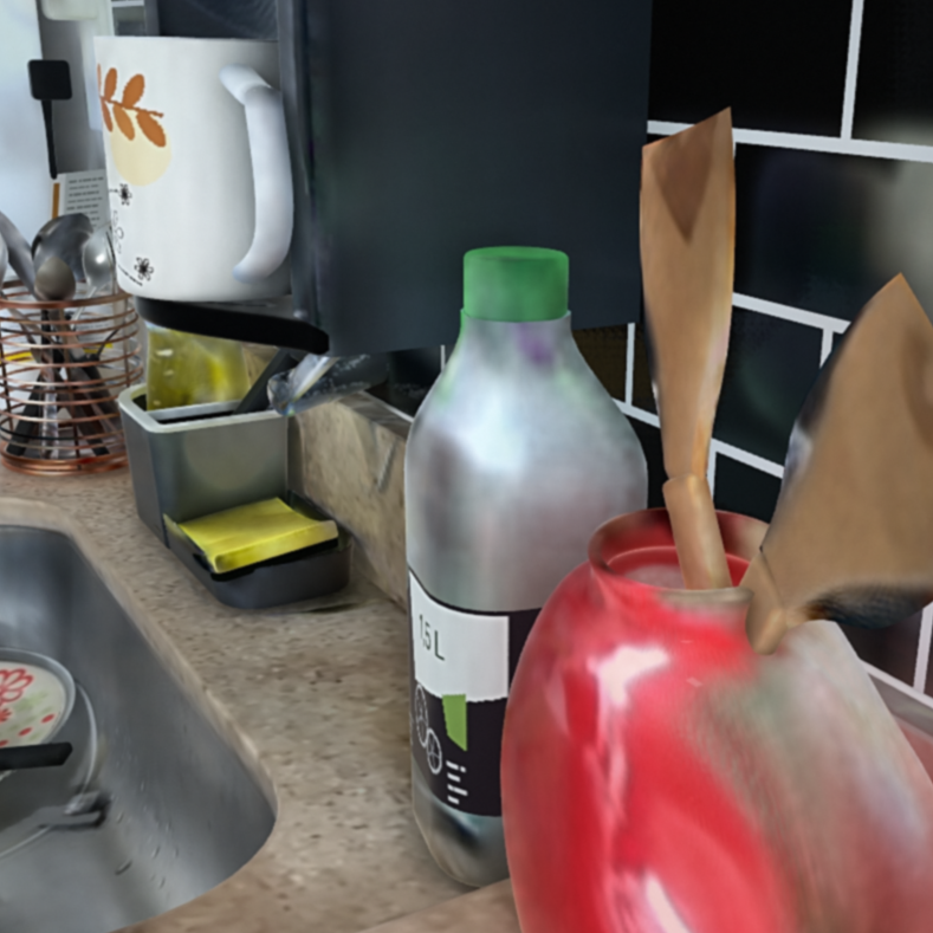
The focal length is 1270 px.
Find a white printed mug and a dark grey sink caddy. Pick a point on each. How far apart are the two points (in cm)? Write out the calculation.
White printed mug: pixel (219, 239), depth ≈ 47.2 cm
Dark grey sink caddy: pixel (207, 473), depth ≈ 78.1 cm
Difference in the image plane ≈ 12.0 cm
Depth difference = 78.1 − 47.2 = 30.9 cm
Straight-line distance = √(difference in the image plane² + depth difference²) = √(12.0² + 30.9²) = 33.1 cm
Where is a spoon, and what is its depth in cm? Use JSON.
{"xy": [50, 279], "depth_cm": 86.4}
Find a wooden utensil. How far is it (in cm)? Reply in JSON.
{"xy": [686, 317], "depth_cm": 37.2}
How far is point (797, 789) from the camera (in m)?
0.31
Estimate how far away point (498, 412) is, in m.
0.42
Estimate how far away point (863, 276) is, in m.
0.41
